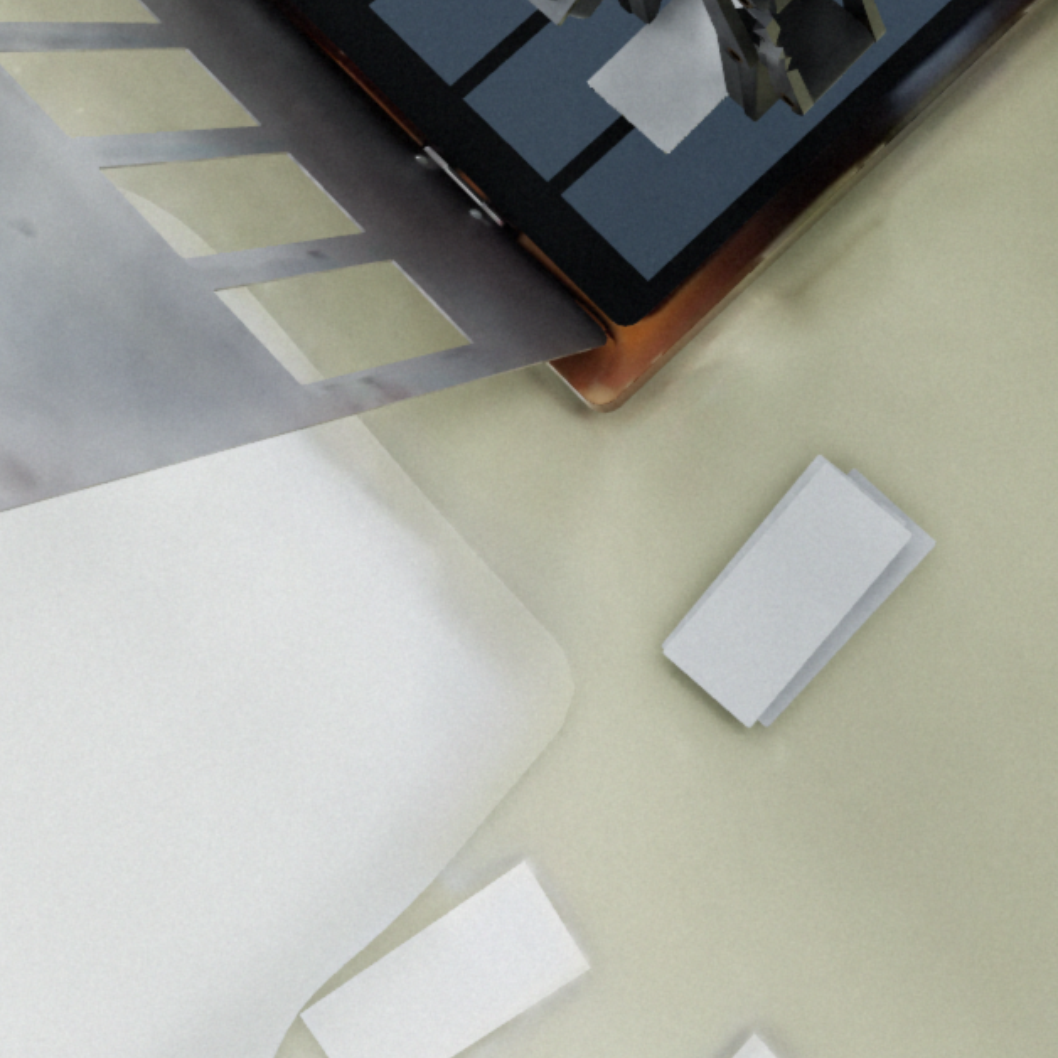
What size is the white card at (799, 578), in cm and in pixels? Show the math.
Physical size ≈ 7.5 cm
Edge pixels: (705, 690), (869, 497)
Apparent size = sqrt((869 - 705)^2 + (690 - 497)^2) = 253 px
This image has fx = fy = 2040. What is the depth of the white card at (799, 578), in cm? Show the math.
Depth = focal length * physical size / apparent size = 2040 * 7.5 / 253 = 60.5 cm
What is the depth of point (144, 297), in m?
0.485
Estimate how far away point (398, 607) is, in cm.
61.0
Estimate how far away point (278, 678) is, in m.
0.601
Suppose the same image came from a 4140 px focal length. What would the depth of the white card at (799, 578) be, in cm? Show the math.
Depth = focal length * physical size / apparent size = 4140 * 7.5 / 253 = 122.7 cm
